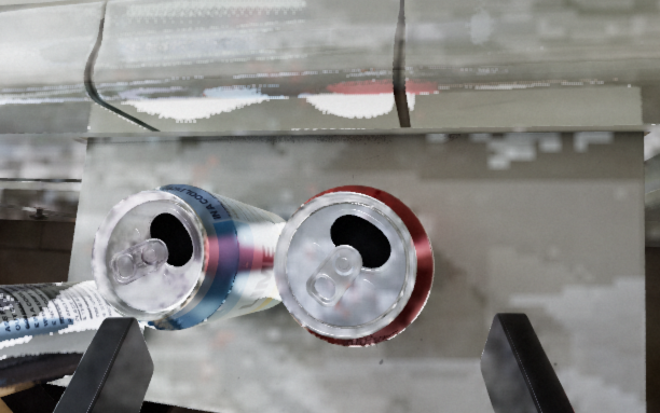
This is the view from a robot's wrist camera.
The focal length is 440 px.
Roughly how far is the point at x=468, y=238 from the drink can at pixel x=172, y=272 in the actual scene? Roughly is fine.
7 inches
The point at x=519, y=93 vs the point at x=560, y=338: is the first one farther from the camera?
nope
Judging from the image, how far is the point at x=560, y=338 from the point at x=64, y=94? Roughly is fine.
12 inches
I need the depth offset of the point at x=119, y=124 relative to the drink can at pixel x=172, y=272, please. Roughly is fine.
3 inches
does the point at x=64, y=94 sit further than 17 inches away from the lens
nope
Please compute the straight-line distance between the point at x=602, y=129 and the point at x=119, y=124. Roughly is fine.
11 inches
